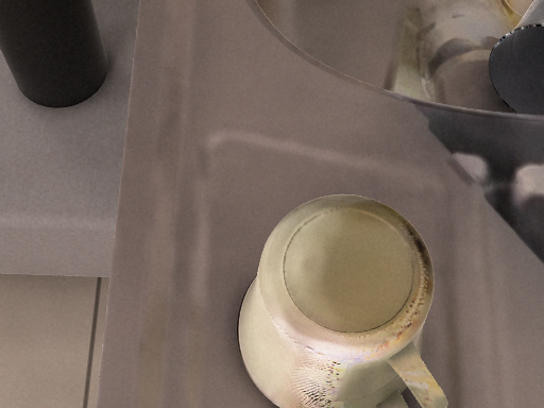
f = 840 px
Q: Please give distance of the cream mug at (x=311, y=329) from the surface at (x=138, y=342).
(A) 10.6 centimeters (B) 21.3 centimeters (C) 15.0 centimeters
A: A
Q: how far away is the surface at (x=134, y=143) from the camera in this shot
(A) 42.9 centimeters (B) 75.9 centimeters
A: A
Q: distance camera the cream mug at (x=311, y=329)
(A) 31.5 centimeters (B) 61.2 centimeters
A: A
